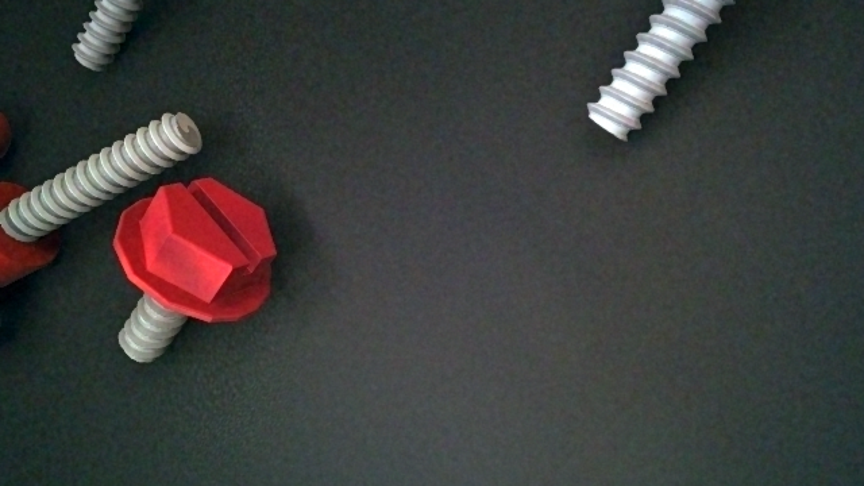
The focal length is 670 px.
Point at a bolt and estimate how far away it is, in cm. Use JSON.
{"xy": [645, 68], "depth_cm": 12.9}
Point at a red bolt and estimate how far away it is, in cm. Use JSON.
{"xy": [213, 255], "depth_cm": 13.7}
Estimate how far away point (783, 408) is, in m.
0.115
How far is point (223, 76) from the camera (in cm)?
19.1
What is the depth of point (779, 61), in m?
0.132
